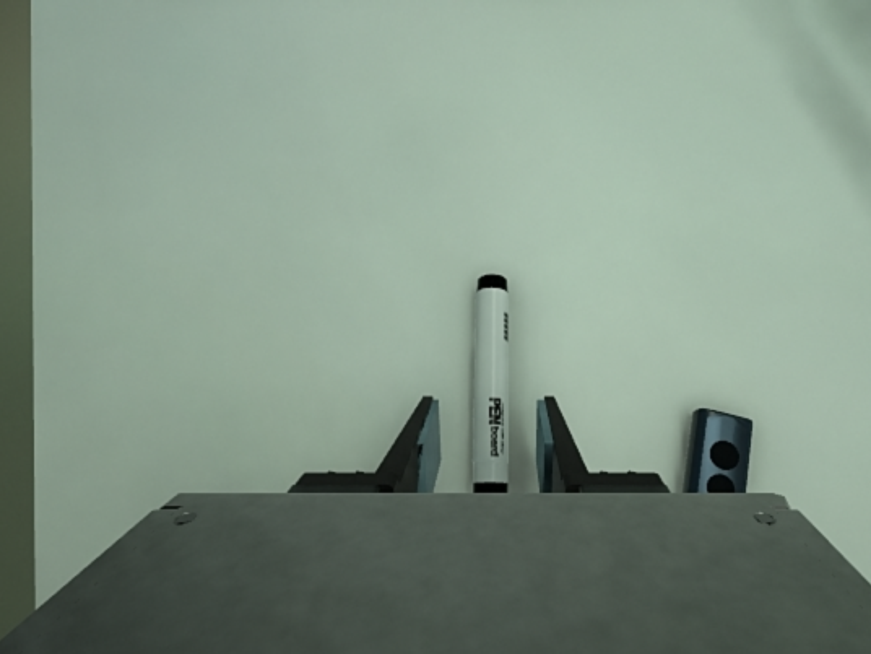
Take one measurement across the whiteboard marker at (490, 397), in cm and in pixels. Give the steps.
Physical size ≈ 10.0 cm
Edges: (490, 273), (490, 481)
Size in pixels = 481 - 273 = 208 px
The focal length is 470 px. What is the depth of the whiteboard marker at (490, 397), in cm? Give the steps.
Distance = focal length * physical size / size in pixels = 470 * 10.0 / 208 = 22.6 cm
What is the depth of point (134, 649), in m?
0.07
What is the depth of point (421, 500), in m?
0.11
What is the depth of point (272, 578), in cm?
9.0
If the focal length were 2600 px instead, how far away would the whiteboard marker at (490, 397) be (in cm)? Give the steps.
Distance = focal length * physical size / size in pixels = 2600 * 10.0 / 208 = 125.0 cm
